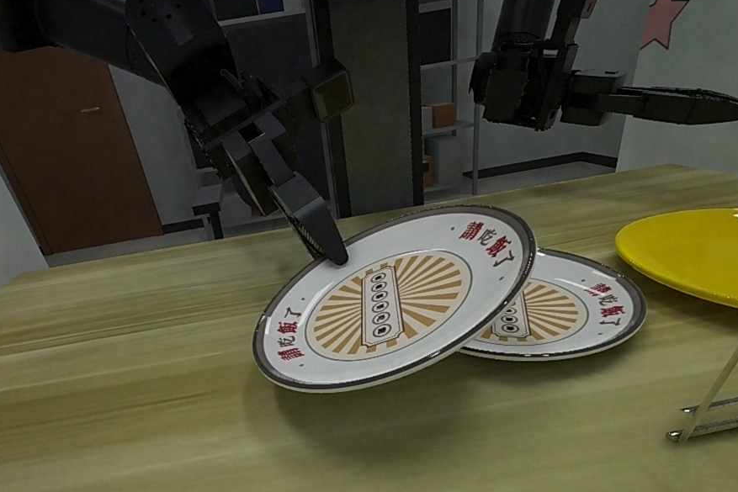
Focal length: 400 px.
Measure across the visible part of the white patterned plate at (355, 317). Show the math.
Real size ≈ 16.9 cm
Opposite edges: (258, 367), (531, 230)
Apparent size = √((531 - 258)² + (367 - 230)²) = 305 px
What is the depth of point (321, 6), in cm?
53.3
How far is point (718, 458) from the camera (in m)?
0.187
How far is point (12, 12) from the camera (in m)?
0.452
